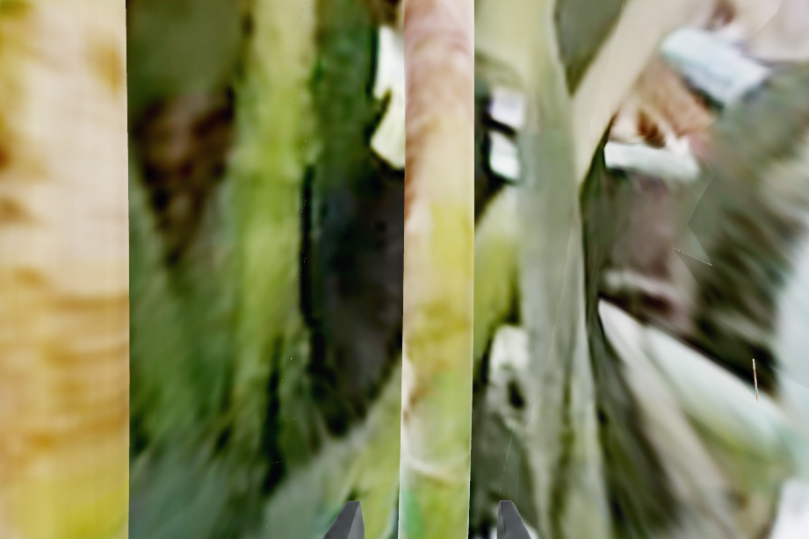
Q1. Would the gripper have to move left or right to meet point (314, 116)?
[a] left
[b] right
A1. [a] left

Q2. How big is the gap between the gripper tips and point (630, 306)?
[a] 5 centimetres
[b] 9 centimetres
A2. [b] 9 centimetres

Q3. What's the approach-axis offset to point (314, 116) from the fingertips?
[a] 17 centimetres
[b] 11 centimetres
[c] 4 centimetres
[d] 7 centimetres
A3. [d] 7 centimetres

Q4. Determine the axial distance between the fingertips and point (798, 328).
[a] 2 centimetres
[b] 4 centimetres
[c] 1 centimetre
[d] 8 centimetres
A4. [b] 4 centimetres

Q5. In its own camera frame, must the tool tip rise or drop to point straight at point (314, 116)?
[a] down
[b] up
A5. [b] up

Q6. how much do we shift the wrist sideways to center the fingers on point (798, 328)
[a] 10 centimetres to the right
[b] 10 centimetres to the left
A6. [a] 10 centimetres to the right

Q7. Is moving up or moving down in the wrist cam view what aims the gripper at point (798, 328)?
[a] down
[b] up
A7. [b] up

